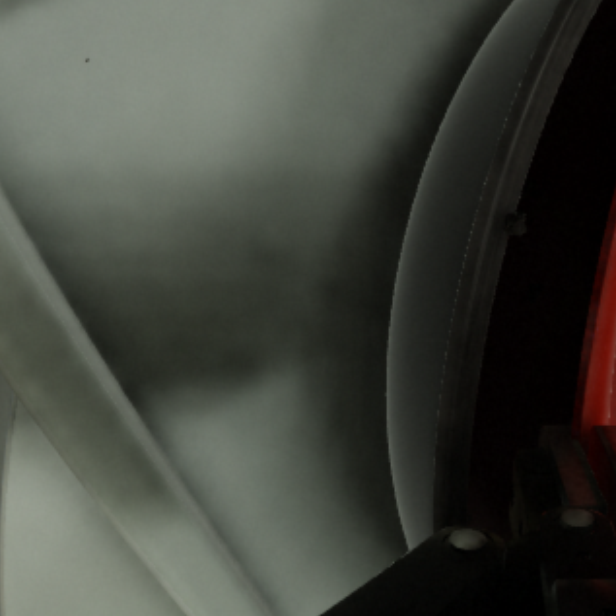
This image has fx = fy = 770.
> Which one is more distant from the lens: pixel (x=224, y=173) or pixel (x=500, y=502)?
pixel (x=500, y=502)
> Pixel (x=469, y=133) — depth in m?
0.145
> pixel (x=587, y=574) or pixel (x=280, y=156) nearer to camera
pixel (x=587, y=574)
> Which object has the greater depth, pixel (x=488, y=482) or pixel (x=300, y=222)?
pixel (x=488, y=482)
